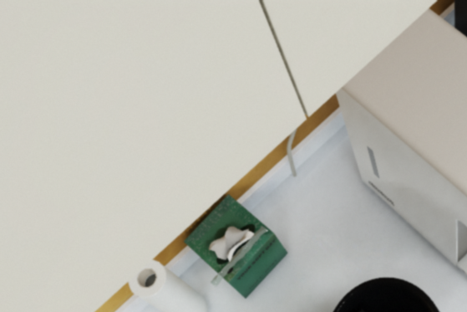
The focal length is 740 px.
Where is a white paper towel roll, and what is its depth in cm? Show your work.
Pixel: (192, 309)
Endpoints: (159, 309), (182, 279)
Span in the image = sqrt((182 - 159)^2 + (309 - 279)^2) = 38 px
True span: about 6.2 cm
Distance from the camera = focal length * true span / span in the image = 740 * 6.2 / 38 = 120.7 cm
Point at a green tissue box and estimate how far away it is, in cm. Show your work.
Pixel: (241, 267)
Endpoints: (203, 221), (264, 278)
Span in the image = sqrt((264 - 203)^2 + (278 - 221)^2) = 83 px
True span: about 15.7 cm
Distance from the camera = focal length * true span / span in the image = 740 * 15.7 / 83 = 140.0 cm
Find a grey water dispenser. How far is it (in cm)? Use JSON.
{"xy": [416, 118], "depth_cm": 101.1}
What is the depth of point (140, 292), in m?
1.180
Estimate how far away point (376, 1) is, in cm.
62.8
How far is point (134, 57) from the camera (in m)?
0.474
